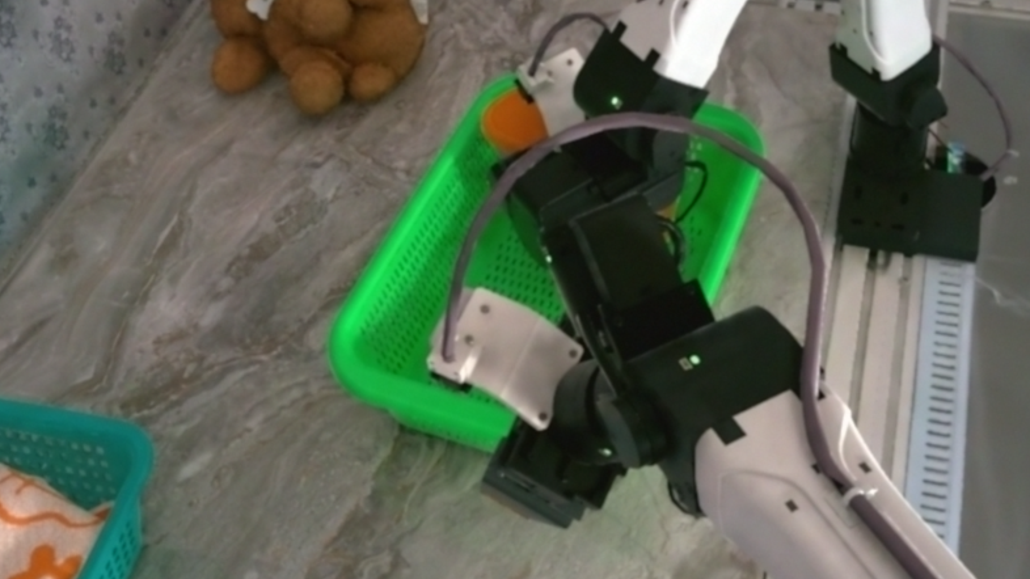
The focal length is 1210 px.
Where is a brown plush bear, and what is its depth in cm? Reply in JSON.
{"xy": [302, 24], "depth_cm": 116.6}
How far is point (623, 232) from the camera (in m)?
0.57
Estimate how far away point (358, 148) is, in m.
1.19
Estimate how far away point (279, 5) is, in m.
1.20
